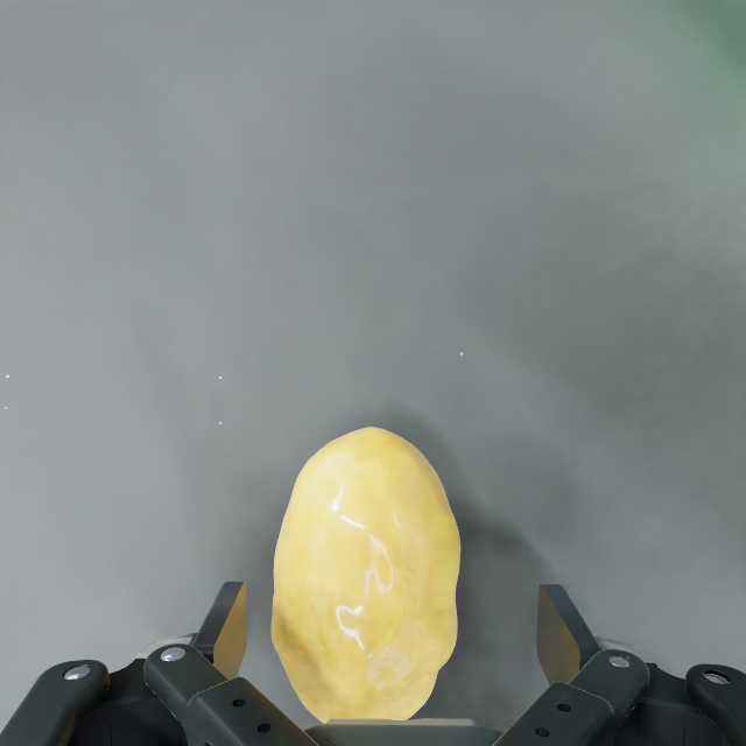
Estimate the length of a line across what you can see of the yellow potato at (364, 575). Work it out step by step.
Physical span ~ 5.5 cm
Endpoints: (274, 571), (456, 580)
Apparent span = sqrt((456 - 274)**2 + (580 - 571)**2) = 182 px
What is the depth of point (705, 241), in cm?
29.4
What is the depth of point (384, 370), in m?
0.273
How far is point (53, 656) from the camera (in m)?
0.236
